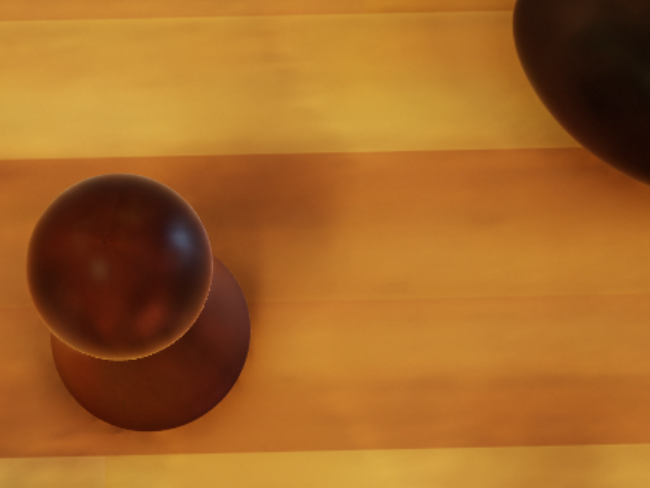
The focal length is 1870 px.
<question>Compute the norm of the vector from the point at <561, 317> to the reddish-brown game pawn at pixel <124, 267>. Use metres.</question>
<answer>0.107 m</answer>
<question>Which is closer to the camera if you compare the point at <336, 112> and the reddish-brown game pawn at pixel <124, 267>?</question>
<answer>the reddish-brown game pawn at pixel <124, 267></answer>
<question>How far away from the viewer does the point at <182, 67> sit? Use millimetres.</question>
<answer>382 mm</answer>
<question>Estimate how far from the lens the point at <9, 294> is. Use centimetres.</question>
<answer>37.0 cm</answer>
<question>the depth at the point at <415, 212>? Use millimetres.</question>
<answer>374 mm</answer>
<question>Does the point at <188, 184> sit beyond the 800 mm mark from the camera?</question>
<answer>no</answer>
